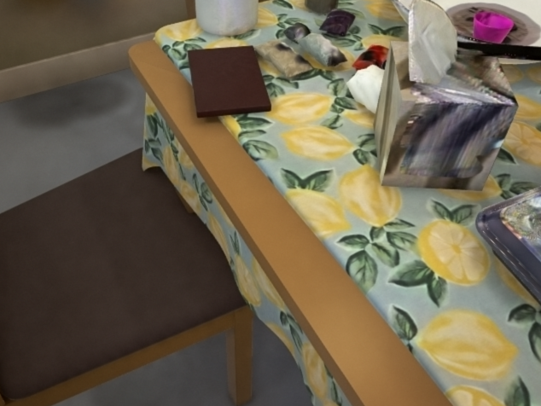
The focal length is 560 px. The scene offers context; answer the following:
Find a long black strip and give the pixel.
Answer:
(530, 55)

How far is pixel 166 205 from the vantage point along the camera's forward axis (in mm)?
1035

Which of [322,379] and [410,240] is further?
[322,379]

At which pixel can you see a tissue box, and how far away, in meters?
(440,105), 0.564 meters

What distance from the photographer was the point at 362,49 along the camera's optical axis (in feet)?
2.798

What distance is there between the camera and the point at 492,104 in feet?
1.840

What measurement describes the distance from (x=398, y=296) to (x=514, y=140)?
0.996ft

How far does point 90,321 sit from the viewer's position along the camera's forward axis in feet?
2.861

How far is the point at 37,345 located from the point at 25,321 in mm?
48

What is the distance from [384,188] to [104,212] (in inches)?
22.32

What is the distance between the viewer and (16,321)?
2.857 ft

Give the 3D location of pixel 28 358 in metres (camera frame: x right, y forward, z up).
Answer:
(-0.353, 0.833, -0.226)

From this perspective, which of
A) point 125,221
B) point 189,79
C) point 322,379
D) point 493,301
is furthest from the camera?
point 125,221

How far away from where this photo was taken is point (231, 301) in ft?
3.023

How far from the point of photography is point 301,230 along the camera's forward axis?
61.9cm

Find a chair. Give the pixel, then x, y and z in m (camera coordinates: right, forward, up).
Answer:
(50, 300), at (-0.346, 0.893, -0.153)

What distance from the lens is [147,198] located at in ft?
3.425

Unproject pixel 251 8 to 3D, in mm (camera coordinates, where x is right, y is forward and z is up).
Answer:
(-30, 853, 304)

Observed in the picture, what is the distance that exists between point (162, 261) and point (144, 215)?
0.112 meters

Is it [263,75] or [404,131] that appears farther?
[263,75]
